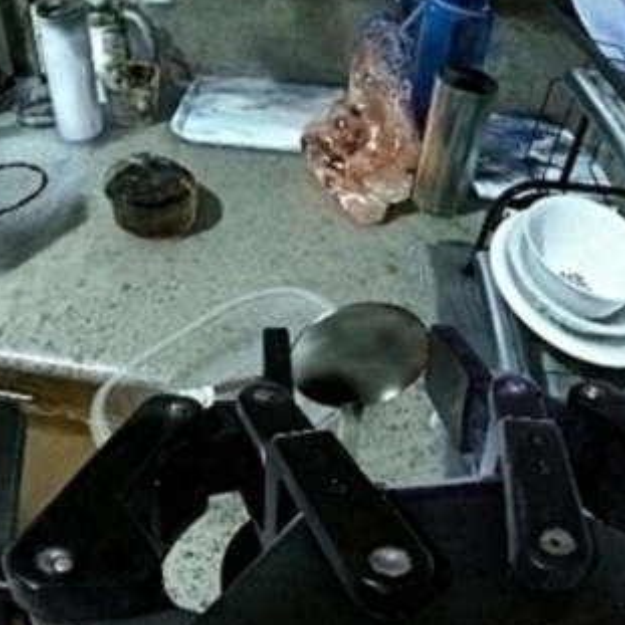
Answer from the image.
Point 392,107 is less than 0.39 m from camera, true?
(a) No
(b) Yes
a
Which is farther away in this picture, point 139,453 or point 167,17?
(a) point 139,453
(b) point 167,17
b
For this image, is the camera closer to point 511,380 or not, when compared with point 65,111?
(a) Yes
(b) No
a
